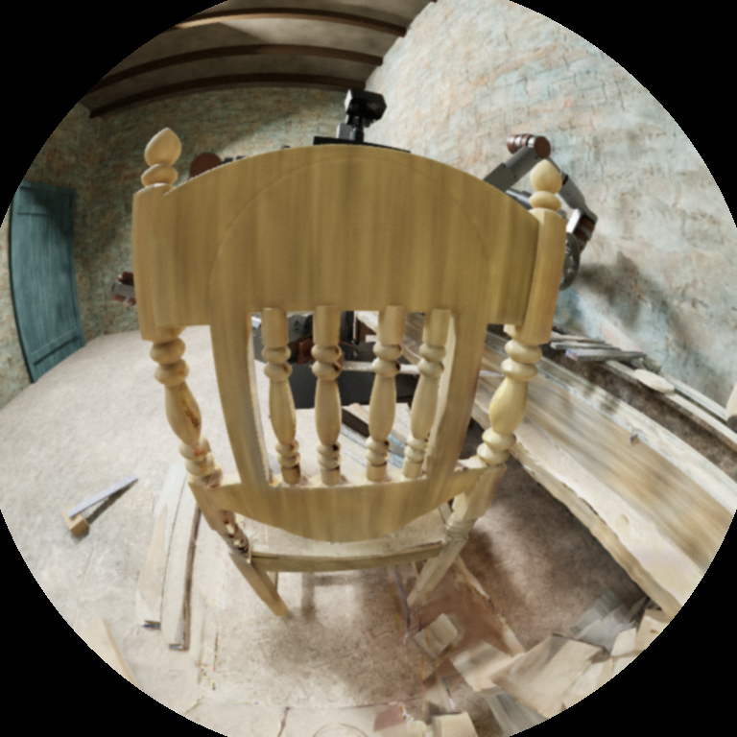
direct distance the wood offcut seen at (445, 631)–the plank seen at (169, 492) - 0.989 m
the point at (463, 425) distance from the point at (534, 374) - 0.095 m
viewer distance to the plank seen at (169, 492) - 0.740 m
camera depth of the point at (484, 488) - 0.315 m
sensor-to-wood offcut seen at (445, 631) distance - 0.408 m
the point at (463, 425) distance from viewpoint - 0.267 m
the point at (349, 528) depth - 0.300 m
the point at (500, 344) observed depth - 0.604 m
